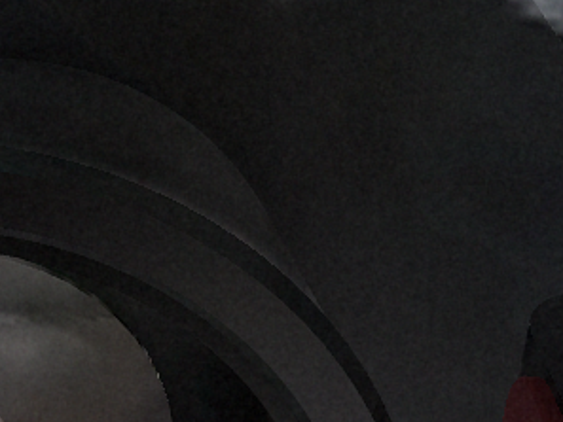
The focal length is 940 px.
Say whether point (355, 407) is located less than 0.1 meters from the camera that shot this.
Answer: No.
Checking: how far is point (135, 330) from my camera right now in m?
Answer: 0.312 meters.
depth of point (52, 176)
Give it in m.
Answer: 0.196 meters.
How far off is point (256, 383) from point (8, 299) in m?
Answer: 0.109 meters.
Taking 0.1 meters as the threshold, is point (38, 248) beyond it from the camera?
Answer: Yes.
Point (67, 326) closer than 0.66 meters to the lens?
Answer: Yes.
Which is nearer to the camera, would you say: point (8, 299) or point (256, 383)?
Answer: Point (256, 383).
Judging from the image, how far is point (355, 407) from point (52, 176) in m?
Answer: 0.090 meters.
